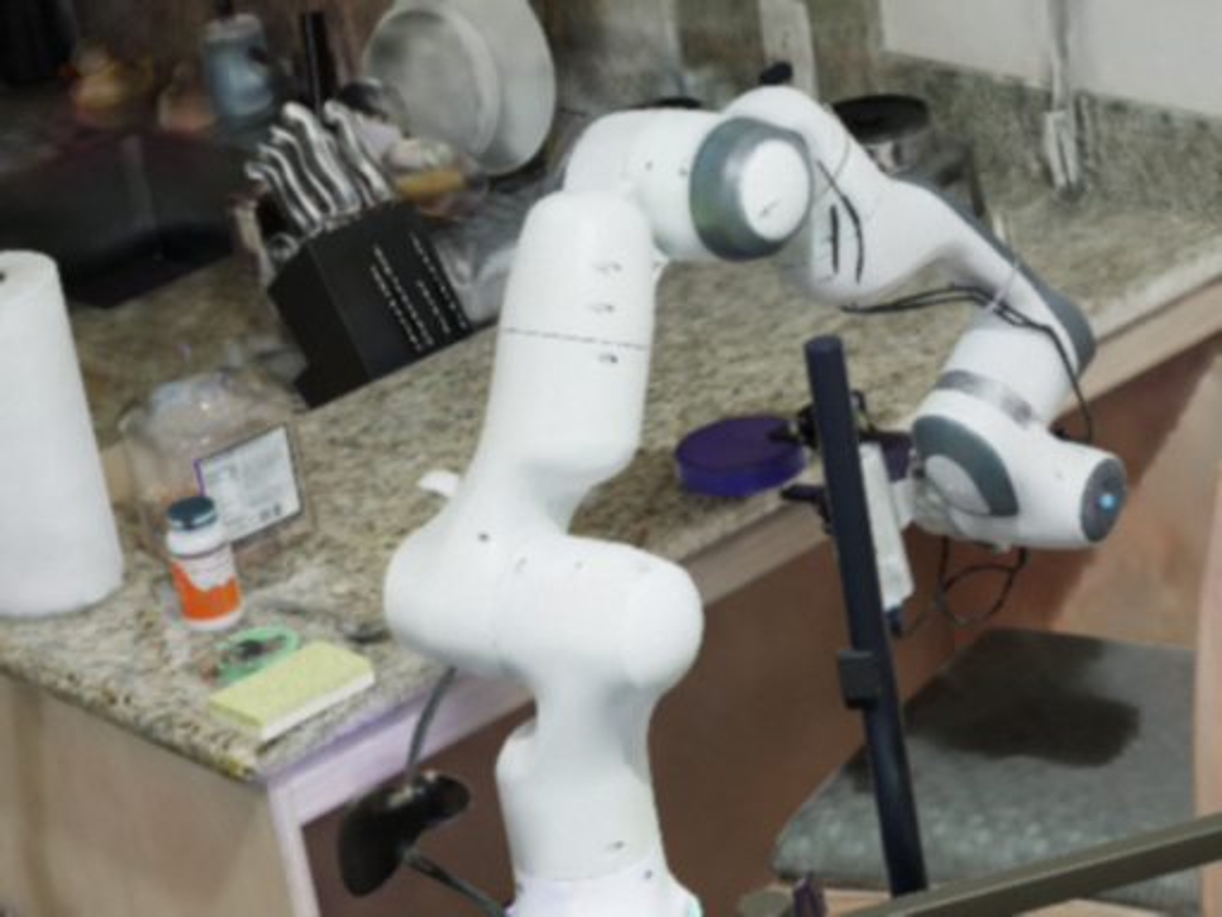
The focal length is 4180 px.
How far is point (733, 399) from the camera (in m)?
3.730
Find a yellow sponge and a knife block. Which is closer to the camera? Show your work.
Yellow sponge: pixel (321, 672), depth: about 330.6 cm
Knife block: pixel (342, 333), depth: about 399.3 cm
Compare the depths: 330.6 < 399.3
Closer: yellow sponge
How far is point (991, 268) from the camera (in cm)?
325.2
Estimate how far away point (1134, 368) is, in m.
3.874
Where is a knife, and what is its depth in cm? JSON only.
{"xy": [297, 151], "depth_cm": 402.8}
